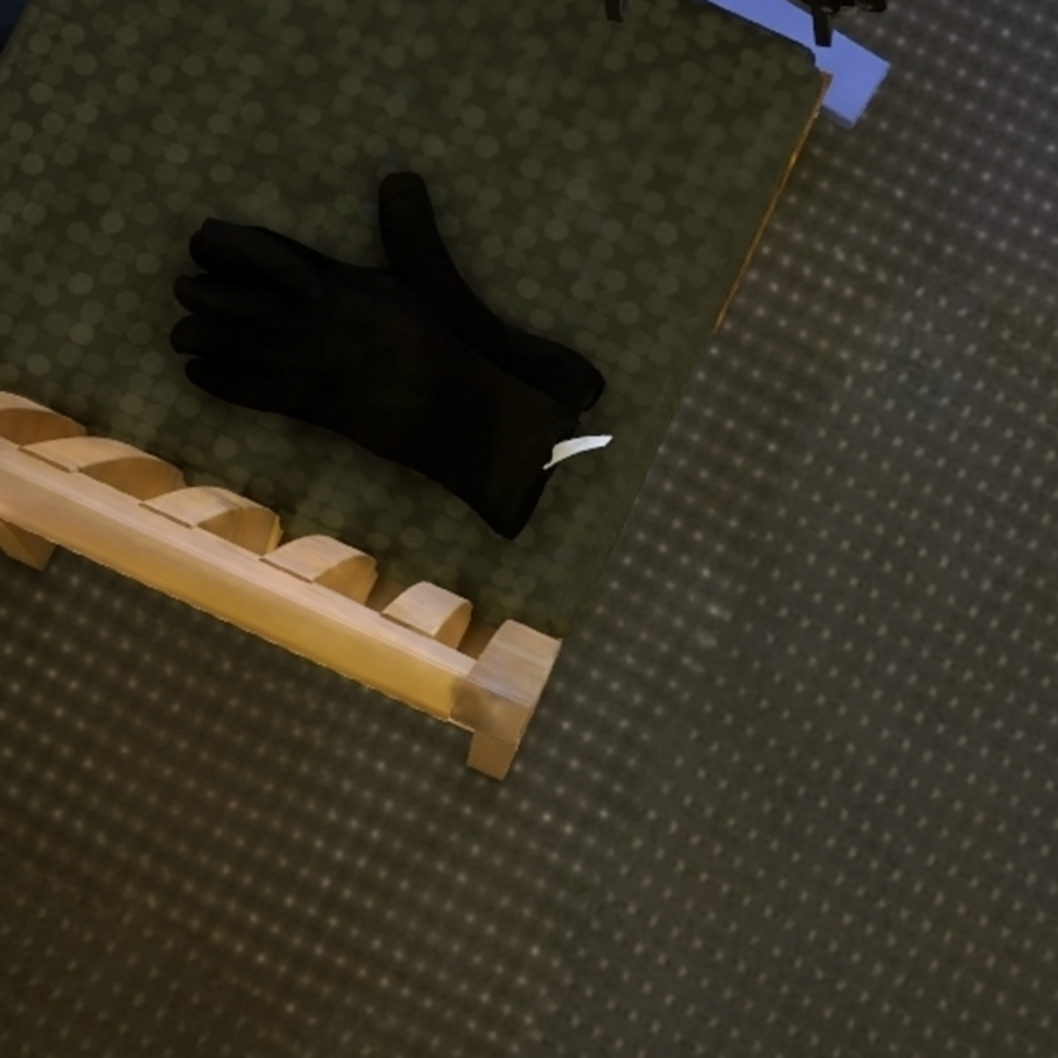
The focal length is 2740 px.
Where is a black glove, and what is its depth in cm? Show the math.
Location: (435, 361)
Endpoints: (201, 229), (580, 414)
Span in pixels = √((580 − 201)² + (414 − 229)²) = 422 px
Physical span ≈ 24.5 cm
Depth = focal length × physical span ÷ span in pixels = 2740 × 24.5 ÷ 422 = 159.1 cm
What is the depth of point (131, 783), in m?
2.28
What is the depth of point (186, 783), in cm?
228.0
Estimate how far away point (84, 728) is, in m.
2.28
